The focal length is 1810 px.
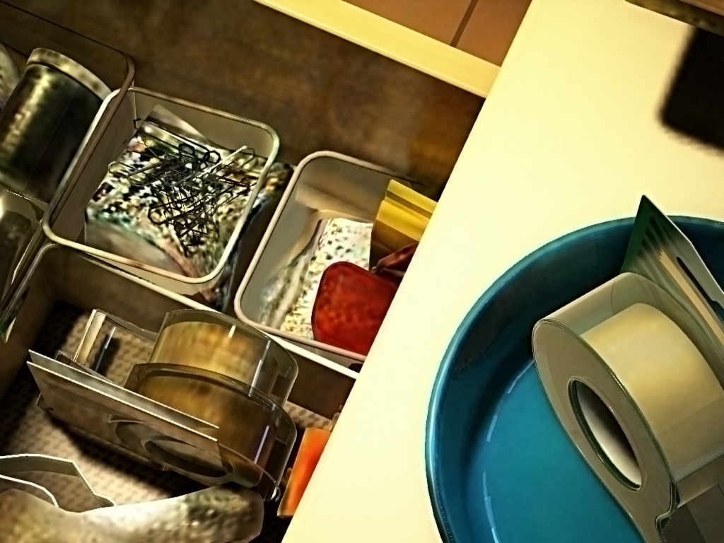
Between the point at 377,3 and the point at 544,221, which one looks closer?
the point at 544,221

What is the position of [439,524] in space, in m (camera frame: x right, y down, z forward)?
(0.018, 0.058, 0.415)

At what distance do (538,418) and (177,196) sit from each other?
0.788 feet

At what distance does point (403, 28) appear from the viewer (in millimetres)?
583

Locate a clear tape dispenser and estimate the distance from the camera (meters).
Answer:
(221,432), 0.596 meters

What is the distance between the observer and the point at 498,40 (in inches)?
60.82

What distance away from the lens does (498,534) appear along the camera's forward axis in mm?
449

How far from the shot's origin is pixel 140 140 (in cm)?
67.7

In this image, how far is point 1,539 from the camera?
0.619 metres

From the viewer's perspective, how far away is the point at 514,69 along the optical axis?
0.503 metres

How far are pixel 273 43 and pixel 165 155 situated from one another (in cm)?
8.6

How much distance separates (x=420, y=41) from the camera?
582 millimetres

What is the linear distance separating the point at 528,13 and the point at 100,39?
212mm

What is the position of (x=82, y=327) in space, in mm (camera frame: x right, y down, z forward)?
(-105, 21, 680)

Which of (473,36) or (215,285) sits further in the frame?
(473,36)

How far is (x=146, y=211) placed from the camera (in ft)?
2.158

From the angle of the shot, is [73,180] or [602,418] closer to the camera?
[602,418]

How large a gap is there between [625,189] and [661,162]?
1.3cm
